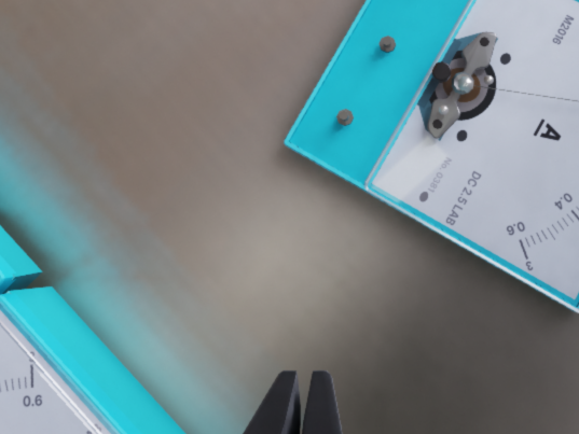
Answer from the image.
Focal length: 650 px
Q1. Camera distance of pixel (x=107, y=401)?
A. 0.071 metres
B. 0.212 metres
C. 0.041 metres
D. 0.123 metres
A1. B

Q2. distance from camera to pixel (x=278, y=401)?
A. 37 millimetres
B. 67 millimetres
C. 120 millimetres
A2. C

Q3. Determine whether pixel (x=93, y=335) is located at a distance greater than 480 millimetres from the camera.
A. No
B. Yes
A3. A

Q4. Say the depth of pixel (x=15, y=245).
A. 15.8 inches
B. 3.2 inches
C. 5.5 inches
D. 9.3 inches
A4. D

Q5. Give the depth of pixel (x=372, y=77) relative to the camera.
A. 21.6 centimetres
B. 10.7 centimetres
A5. A

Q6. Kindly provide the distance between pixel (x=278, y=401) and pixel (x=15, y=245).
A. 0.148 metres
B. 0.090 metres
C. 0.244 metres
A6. A

